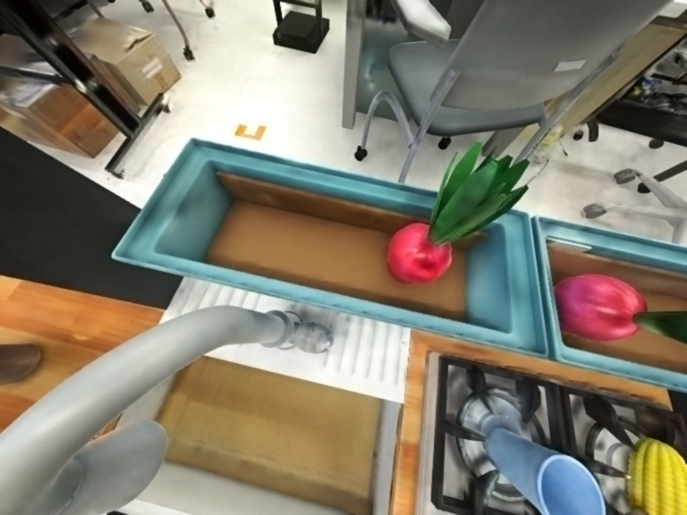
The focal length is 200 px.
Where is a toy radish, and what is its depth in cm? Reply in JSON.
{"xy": [606, 297], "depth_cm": 13.1}
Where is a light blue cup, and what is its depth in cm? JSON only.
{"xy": [549, 492], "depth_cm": 18.1}
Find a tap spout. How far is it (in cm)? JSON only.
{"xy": [71, 479], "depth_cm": 8.0}
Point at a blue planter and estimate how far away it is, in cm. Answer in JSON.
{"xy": [275, 250], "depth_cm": 18.4}
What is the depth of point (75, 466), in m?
0.08
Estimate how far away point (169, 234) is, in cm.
14.3
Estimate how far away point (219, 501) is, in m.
0.24
